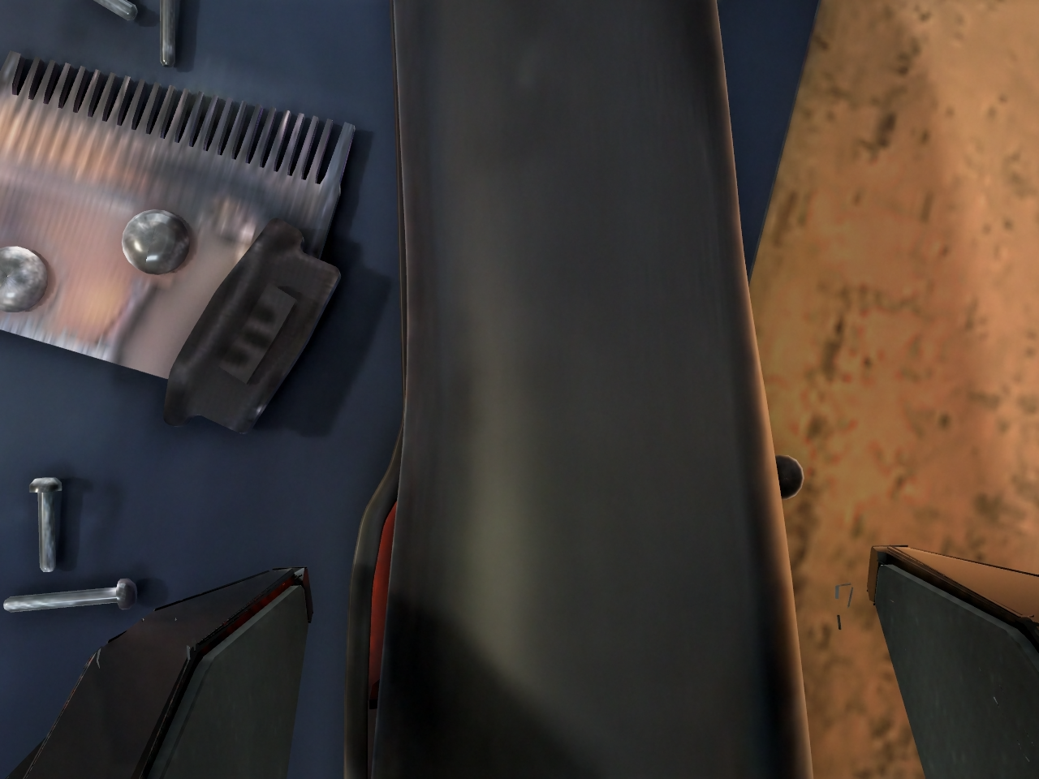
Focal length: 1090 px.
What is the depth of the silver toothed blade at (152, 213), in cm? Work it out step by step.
Actual size ≈ 3.4 cm
Endpoints: (120, 365), (174, 113)
Size in the image = √((174 − 120)² + (365 − 113)²) = 258 px
Depth = focal length × actual size ÷ size in the image = 1090 × 3.4 ÷ 258 = 14.4 cm
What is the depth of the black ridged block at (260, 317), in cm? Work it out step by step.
Actual size ≈ 2.4 cm
Endpoints: (202, 416), (302, 248)
Size in the image = √((302 − 202)² + (416 − 248)²) = 196 px
Depth = focal length × actual size ÷ size in the image = 1090 × 2.4 ÷ 196 = 13.3 cm
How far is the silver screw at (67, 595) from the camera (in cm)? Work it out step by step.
Actual size ≈ 1.6 cm
Endpoints: (9, 597), (137, 593)
Size in the image = √((137 − 9)² + (597 − 593)²) = 128 px
Depth = focal length × actual size ÷ size in the image = 1090 × 1.6 ÷ 128 = 13.6 cm
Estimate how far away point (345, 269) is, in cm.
14.6
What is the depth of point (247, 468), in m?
0.142
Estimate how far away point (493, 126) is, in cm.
10.1
